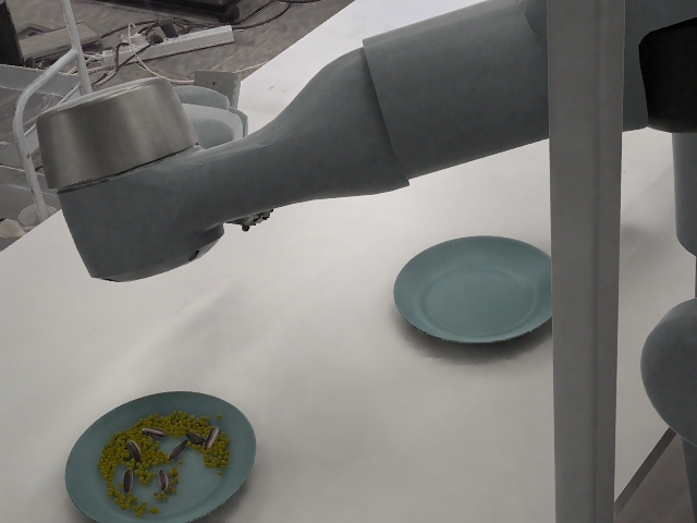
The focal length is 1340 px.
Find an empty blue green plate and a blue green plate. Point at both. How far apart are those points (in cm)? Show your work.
Empty blue green plate: pixel (510, 301), depth: about 143.2 cm
Blue green plate: pixel (85, 482), depth: about 127.1 cm
Offset across the image: about 45.5 cm
Depth offset = 143.2 - 127.1 = 16.1 cm
Distance = sqrt(offset across the image^2 + depth offset^2) = sqrt(45.5^2 + 16.1^2) = 48.3 cm
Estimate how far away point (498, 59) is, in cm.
74.9
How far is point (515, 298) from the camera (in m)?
1.435
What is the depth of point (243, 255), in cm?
155.7
